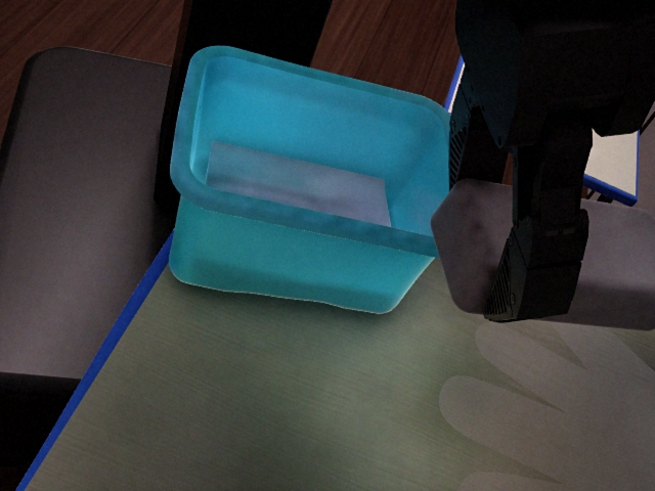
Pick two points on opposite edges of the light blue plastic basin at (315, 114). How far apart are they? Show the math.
True size ≈ 16.2 cm
Edge pixels: (290, 298), (325, 71)
Size in pixels = √((325 − 290)² + (298 − 71)²) = 230 px
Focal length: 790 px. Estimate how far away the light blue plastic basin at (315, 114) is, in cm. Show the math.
Distance from the camera = focal length × true size / size in pixels = 790 × 16.2 / 230 = 55.6 cm
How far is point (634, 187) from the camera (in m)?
1.258
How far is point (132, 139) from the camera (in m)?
1.165
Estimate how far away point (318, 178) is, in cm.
59.8
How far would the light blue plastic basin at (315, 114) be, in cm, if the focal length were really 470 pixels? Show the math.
Distance from the camera = focal length × true size / size in pixels = 470 × 16.2 / 230 = 33.1 cm
